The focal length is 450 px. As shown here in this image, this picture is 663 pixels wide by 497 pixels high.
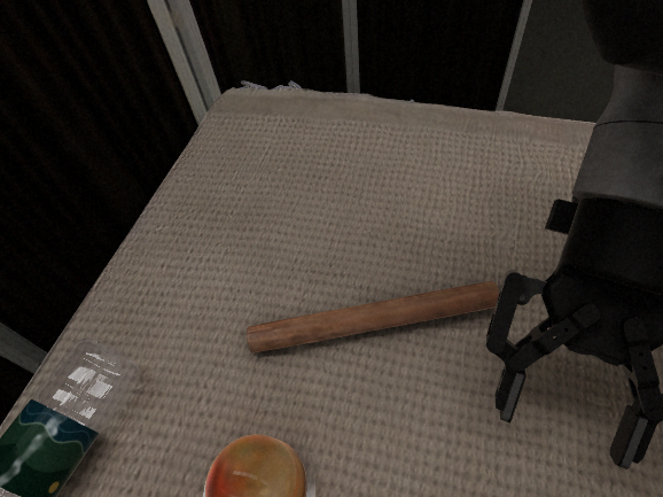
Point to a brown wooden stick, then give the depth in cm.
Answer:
[327, 321], 41.7 cm

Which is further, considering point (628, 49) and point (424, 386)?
point (424, 386)

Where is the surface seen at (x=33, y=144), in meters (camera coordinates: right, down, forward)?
(-0.389, -0.137, 0.602)

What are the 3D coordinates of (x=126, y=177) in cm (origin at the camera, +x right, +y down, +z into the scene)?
(-33.1, -11.5, 74.1)

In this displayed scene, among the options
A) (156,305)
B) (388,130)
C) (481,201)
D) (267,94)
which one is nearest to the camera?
(156,305)

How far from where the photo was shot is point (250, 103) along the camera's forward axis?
65.8 cm

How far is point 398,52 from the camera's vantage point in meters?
1.267

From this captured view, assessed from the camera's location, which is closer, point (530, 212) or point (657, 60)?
point (657, 60)

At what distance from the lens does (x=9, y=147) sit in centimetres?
58.5

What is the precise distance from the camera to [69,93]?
1.977 feet

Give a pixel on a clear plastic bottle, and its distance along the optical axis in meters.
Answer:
[64,398], 0.359 meters

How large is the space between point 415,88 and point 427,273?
105.9 centimetres

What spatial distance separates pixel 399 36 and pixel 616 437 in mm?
1160

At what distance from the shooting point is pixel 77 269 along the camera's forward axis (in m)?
0.784

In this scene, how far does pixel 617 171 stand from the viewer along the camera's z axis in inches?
10.67

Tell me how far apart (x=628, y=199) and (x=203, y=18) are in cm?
70.0

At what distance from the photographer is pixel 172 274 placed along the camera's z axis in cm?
49.5

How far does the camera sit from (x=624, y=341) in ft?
0.958

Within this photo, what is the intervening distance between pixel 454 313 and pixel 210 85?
0.618 metres
